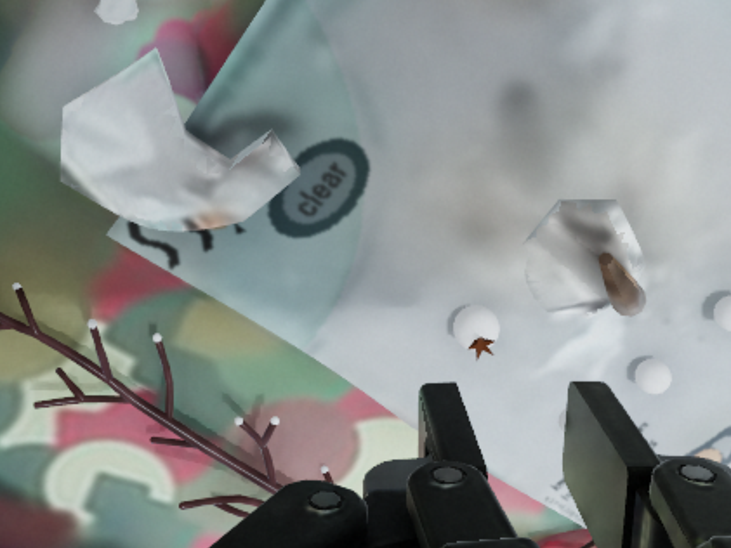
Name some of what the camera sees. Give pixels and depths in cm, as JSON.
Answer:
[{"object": "white ball", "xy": [471, 323], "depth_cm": 22.7}, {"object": "stick", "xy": [632, 300], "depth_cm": 20.9}, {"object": "crumpled white scrap", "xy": [108, 125], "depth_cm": 19.6}, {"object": "brown twig", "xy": [132, 399], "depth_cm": 23.4}]

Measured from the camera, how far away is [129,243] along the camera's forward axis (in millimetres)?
214

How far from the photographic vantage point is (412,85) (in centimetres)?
20.6

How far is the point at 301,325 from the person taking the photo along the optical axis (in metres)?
0.23

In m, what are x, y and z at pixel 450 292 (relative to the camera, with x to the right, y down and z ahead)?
(0.023, 0.005, 0.231)

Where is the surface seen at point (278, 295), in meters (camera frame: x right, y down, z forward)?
(-0.023, 0.006, 0.226)

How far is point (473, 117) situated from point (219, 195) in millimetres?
66

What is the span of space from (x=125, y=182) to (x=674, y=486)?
5.40 inches

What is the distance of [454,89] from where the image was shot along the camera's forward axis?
20.8 centimetres

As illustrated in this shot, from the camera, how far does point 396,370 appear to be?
0.782 feet

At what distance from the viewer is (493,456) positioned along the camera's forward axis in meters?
0.26

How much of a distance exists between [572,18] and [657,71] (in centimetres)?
2.7

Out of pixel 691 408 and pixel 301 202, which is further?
pixel 691 408

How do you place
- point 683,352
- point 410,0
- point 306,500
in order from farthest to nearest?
1. point 683,352
2. point 410,0
3. point 306,500

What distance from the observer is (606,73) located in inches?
8.17

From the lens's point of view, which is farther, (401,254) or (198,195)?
(401,254)

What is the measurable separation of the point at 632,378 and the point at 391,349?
0.244 feet

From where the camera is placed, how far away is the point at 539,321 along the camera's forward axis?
0.24 metres
